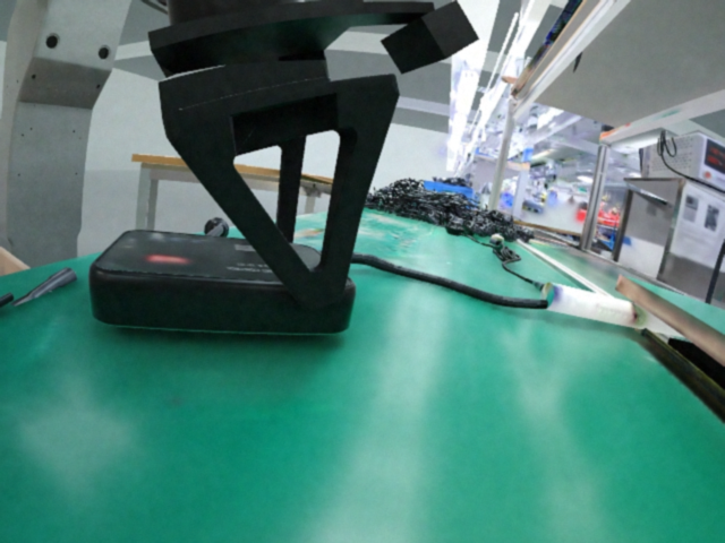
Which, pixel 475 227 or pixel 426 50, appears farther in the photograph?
pixel 475 227

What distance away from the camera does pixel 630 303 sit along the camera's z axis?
0.239 meters

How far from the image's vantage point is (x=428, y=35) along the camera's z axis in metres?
0.138

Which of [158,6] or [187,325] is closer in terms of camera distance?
[187,325]

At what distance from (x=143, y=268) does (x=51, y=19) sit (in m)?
0.698

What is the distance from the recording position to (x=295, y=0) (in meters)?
0.113

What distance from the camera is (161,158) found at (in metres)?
1.273

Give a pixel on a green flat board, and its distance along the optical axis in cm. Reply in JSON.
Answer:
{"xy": [673, 306], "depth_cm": 18.0}

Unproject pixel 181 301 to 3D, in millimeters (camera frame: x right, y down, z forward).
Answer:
(-60, 10, 114)

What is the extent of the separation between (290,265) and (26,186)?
2.449ft

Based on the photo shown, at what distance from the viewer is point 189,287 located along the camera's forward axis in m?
0.114

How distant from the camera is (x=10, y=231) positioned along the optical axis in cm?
48.4

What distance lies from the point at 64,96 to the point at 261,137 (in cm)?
74.7

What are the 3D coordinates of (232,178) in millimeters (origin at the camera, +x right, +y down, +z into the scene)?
(-35, -25, 94)

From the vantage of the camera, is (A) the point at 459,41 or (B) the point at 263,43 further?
(A) the point at 459,41

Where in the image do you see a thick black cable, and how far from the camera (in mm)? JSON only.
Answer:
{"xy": [385, 265], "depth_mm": 276}

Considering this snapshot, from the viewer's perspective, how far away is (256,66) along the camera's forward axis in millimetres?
82

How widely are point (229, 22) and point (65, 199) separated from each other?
0.773 m

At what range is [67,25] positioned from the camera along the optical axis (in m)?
0.412
